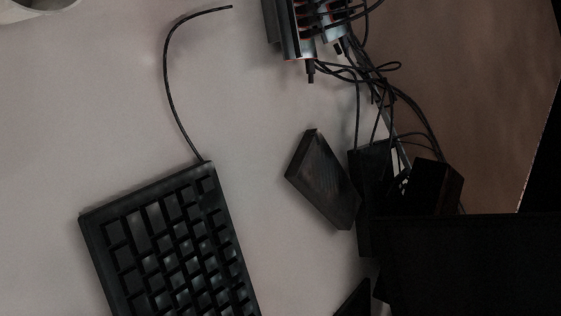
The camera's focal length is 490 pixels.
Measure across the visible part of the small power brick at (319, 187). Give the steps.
Real size ≈ 6.9 cm
Opposite edges: (307, 200), (341, 166)
Size in pixels = √((341 − 307)² + (200 − 166)²) = 48 px
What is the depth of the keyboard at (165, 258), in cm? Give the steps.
Real size ≈ 14.1 cm
Opposite edges: (99, 280), (236, 237)
Size in pixels = √((236 − 99)² + (280 − 237)²) = 144 px
Depth = focal length × real size / size in pixels = 490 × 14.1 / 144 = 48.0 cm
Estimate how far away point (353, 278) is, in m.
0.711
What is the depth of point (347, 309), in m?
0.680
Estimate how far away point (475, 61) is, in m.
1.141
